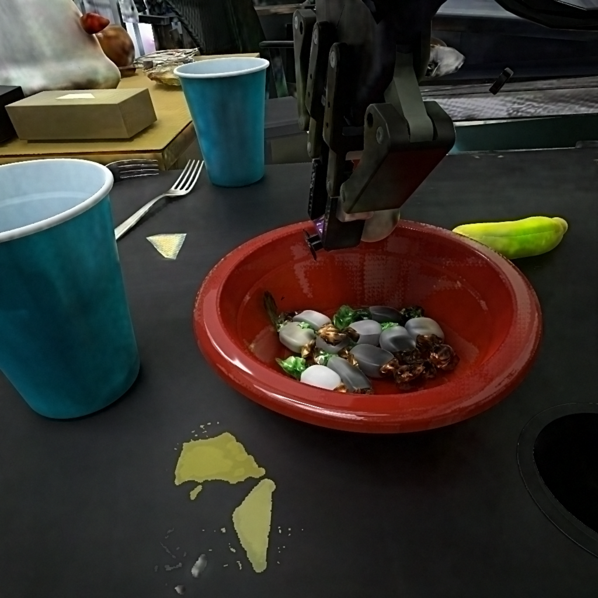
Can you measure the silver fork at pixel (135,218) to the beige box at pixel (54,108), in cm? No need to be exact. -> 26 centimeters or so.
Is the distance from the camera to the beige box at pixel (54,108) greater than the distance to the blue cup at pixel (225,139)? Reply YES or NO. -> YES.
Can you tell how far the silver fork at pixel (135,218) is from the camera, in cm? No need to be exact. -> 45 centimeters, roughly.
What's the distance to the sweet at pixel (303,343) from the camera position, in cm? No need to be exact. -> Approximately 27 centimeters.
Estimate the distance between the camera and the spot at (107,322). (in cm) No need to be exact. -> Estimated at 23 centimeters.
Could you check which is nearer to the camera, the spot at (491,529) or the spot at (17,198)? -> The spot at (491,529), it seems.
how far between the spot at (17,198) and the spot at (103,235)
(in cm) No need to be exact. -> They're about 7 centimeters apart.
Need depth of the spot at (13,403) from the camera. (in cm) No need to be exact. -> Estimated at 27 centimeters.
